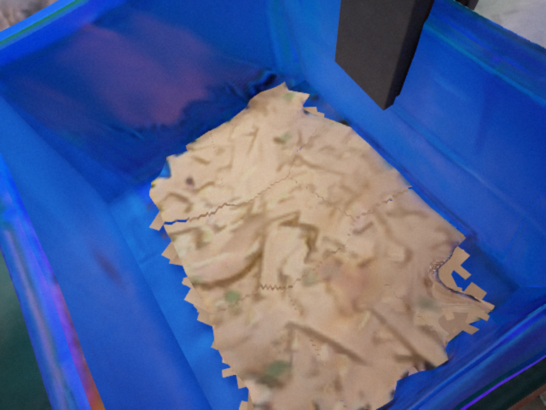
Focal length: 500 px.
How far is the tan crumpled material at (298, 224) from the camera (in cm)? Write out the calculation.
Physical span: about 2.8 cm
Opposite edges: (252, 253), (332, 204)
Span in the image = sqrt((332 - 252)^2 + (253 - 204)^2) = 94 px
Distance = focal length * physical span / span in the image = 500 * 2.8 / 94 = 14.9 cm
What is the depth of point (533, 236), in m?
0.118
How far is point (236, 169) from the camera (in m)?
0.172
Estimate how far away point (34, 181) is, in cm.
12.4
